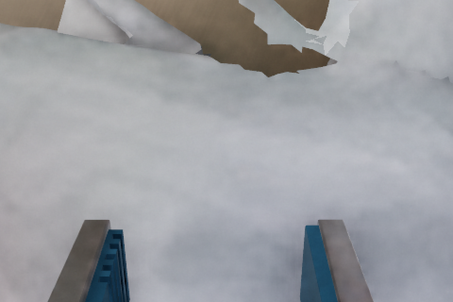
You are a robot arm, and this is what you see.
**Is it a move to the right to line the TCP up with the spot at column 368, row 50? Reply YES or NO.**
YES

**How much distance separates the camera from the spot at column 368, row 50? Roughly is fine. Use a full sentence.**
The camera is separated from the spot at column 368, row 50 by 19 cm.

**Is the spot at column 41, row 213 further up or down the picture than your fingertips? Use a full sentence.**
The spot at column 41, row 213 is further up in the picture.

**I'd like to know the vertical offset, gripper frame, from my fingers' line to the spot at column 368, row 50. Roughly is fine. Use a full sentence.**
Measured in the wrist cam image, the spot at column 368, row 50's vertical distance from the end effector's aim line is 3 cm up.

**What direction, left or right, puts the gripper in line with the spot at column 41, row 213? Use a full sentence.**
To line up with the spot at column 41, row 213, the gripper must shift left.

